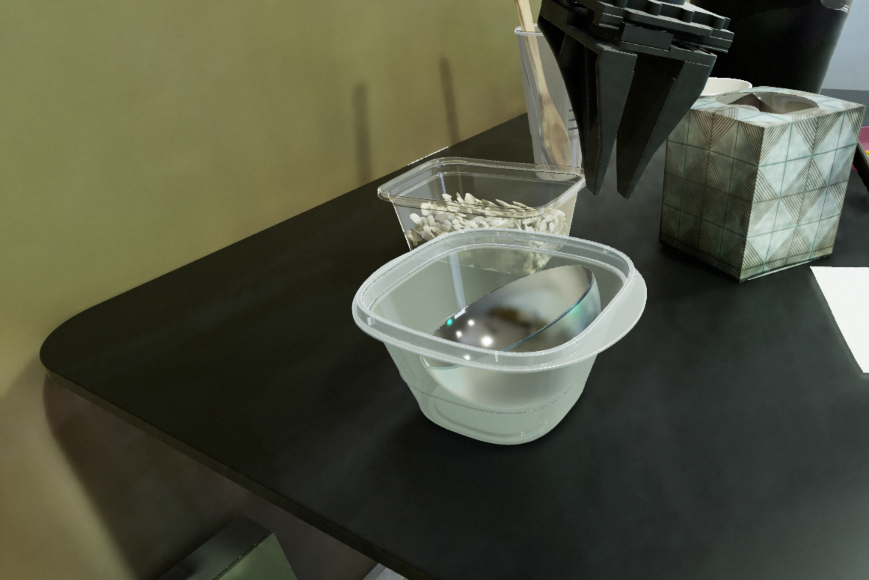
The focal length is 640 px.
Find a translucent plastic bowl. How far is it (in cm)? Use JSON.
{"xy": [455, 379], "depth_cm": 36.3}
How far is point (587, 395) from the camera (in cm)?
43.9
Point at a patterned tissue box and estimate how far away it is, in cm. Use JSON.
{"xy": [774, 152], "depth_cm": 49.8}
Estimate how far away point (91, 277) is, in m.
0.607
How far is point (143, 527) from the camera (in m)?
0.730
